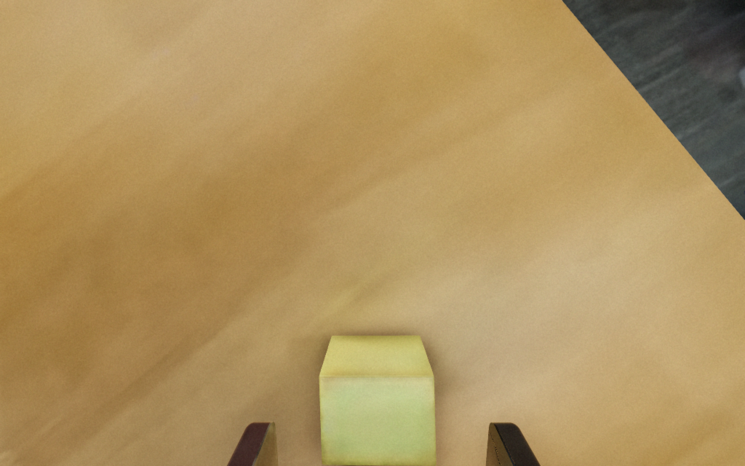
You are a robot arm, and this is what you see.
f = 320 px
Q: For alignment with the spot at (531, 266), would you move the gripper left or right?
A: Right.
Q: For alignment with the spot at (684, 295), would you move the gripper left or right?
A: Right.
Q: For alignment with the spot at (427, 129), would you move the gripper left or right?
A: Right.
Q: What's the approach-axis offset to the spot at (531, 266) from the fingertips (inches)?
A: 1.5 in.
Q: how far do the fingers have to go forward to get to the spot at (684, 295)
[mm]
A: 36 mm.
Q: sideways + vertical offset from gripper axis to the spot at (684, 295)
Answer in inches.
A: Right: 4.6 in; up: 1.1 in.
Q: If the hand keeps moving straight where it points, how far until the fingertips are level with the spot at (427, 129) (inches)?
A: 2.0 in.
